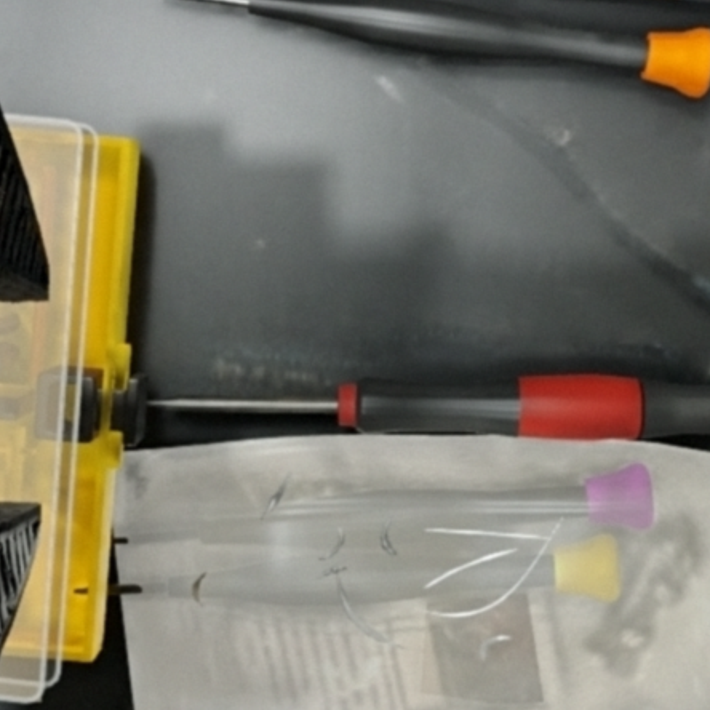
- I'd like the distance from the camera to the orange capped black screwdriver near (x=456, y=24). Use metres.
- It's roughly 0.264 m from the lens.
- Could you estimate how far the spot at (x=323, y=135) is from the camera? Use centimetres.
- Close to 27.8 cm.
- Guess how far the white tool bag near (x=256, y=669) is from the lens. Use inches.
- Looks like 11.2 in.
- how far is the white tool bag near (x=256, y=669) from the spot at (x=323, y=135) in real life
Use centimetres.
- roughly 11.7 cm
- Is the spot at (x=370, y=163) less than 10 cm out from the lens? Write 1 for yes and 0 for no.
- 0
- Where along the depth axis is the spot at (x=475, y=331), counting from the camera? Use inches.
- Maybe 11.1 in.
